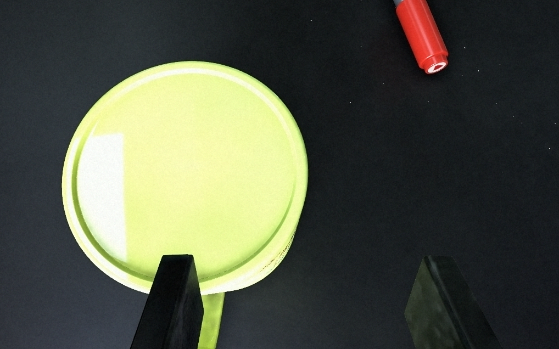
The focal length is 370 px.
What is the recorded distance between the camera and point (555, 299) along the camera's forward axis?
208 mm

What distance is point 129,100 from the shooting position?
0.135 meters

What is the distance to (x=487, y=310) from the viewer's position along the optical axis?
20.6 cm

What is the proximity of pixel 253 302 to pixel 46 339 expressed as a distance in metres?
0.112

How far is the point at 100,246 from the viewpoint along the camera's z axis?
0.121 metres

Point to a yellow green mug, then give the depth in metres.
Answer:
(155, 137), 0.131 metres

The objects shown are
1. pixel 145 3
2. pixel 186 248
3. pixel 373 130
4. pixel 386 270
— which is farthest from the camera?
pixel 145 3

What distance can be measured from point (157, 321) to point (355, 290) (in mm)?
158

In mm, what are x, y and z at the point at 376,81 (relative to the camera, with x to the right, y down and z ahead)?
(63, -60, 243)

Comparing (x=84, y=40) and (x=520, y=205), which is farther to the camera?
(x=84, y=40)

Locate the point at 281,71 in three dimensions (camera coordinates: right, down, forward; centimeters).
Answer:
(0.2, -6.7, 24.4)

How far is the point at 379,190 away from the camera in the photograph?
0.224 metres

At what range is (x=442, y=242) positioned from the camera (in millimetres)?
216

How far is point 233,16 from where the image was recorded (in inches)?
10.03

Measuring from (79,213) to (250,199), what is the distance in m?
0.056

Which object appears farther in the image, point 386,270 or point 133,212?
point 386,270

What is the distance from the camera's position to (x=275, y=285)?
0.685 feet

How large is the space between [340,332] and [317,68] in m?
0.161
